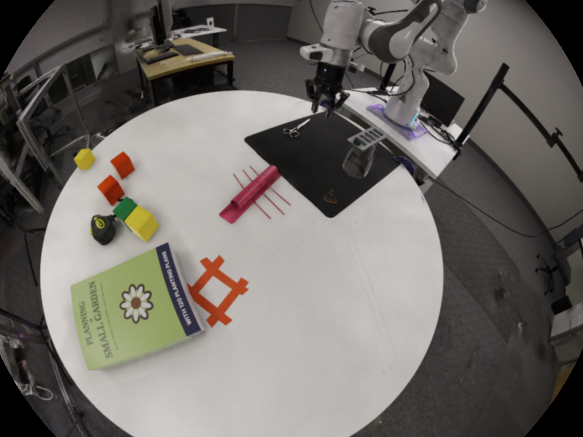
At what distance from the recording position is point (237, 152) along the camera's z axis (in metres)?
0.60

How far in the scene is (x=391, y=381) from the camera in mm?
326

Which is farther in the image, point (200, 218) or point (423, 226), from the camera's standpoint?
point (423, 226)

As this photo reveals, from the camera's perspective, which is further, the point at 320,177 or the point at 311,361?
the point at 320,177

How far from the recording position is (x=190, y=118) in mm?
676

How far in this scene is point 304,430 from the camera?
0.855 feet

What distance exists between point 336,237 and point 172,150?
0.53 m

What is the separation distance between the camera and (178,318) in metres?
0.31

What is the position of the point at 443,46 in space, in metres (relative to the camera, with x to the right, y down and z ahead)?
(0.541, -0.611, 0.480)

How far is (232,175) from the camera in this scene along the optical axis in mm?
553

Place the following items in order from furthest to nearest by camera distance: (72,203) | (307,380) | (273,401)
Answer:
(72,203)
(307,380)
(273,401)

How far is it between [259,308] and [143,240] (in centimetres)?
29.4

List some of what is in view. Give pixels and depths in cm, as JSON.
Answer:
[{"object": "black mat", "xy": [305, 154], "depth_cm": 63.6}, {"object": "magenta long holder", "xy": [232, 216], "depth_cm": 48.2}, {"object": "green book", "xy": [148, 315], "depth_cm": 29.5}, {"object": "lone yellow cube", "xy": [86, 156], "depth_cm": 46.4}, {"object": "orange-red flat lattice", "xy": [214, 270], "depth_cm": 40.9}]

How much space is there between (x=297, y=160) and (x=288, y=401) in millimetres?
582

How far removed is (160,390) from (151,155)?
605mm

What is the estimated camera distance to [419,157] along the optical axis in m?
0.73

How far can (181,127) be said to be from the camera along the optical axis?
643 millimetres

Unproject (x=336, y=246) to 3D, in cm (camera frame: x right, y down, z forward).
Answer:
(10.2, 6.2, 48.4)
